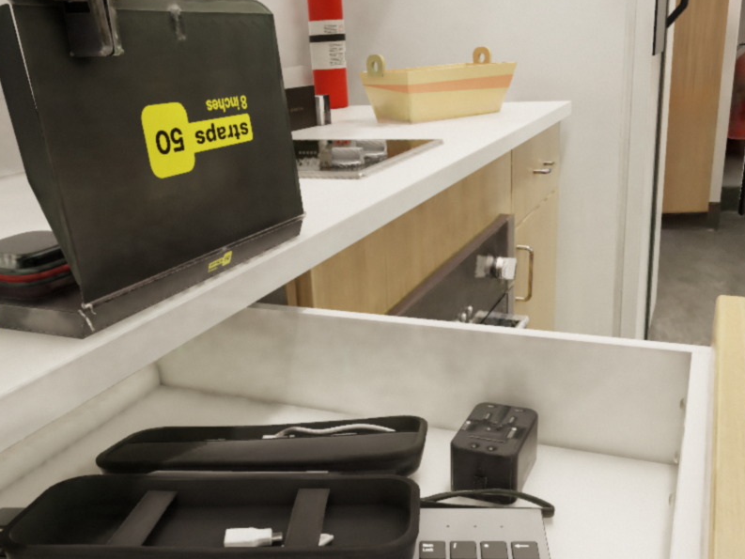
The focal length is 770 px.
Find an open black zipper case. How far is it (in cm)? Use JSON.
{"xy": [369, 496], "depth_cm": 49.5}
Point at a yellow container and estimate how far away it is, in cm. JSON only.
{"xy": [406, 97], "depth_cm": 138.8}
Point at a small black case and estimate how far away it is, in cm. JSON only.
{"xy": [42, 259], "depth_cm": 50.1}
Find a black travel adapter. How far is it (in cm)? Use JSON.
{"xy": [500, 452], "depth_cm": 52.8}
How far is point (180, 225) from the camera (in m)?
0.501
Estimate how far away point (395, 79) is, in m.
1.386
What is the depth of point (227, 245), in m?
0.547
